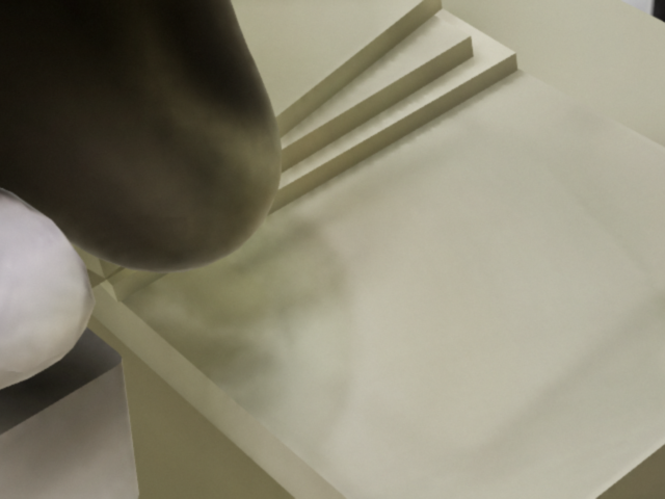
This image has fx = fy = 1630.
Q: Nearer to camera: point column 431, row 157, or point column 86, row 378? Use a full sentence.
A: Point column 431, row 157 and point column 86, row 378 differ in depth, and the closer of them is point column 86, row 378.
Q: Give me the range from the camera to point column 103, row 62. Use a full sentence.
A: In this image, the depth of point column 103, row 62 is roughly 12.4 inches.
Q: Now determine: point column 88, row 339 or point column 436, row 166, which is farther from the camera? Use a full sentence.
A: In terms of distance to the camera, between point column 88, row 339 and point column 436, row 166 the larger belongs to point column 436, row 166.
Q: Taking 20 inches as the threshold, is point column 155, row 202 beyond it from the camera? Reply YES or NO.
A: NO.
